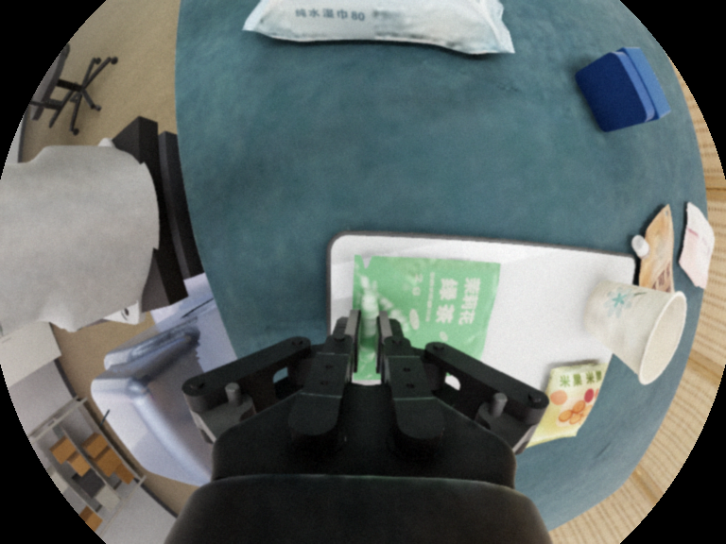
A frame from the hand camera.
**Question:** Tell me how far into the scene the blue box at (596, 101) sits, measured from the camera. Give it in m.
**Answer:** 0.120 meters

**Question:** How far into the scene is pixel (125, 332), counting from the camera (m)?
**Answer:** 1.103 meters

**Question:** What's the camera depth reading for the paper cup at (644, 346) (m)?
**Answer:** 0.091 meters

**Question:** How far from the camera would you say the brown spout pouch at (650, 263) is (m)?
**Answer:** 0.145 meters

